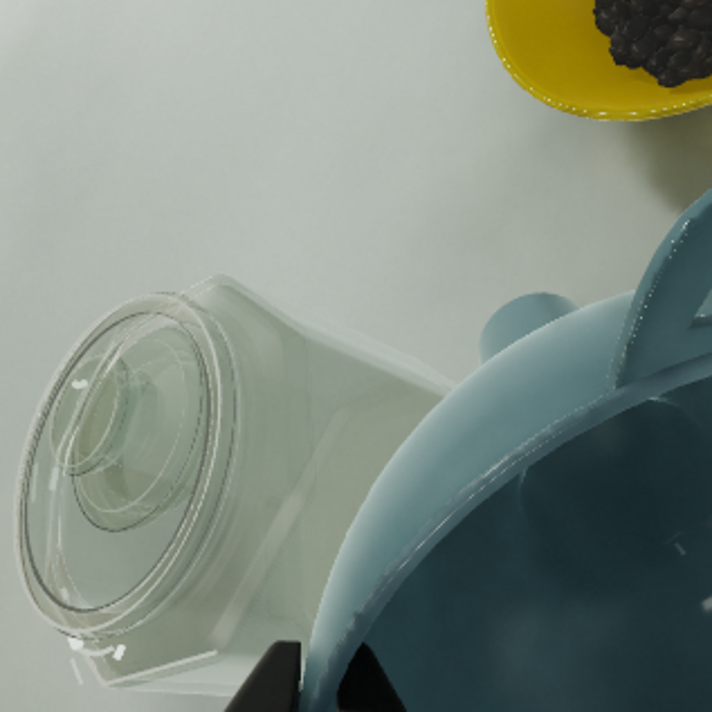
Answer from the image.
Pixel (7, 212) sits 0.68 metres from the camera.
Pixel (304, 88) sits 0.48 metres from the camera.
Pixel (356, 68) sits 0.46 metres from the camera.
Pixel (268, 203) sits 0.48 metres from the camera.
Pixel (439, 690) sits 0.14 metres from the camera.
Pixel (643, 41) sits 0.32 metres from the camera.
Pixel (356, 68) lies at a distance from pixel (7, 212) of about 0.32 metres.
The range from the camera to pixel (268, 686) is 0.09 metres.
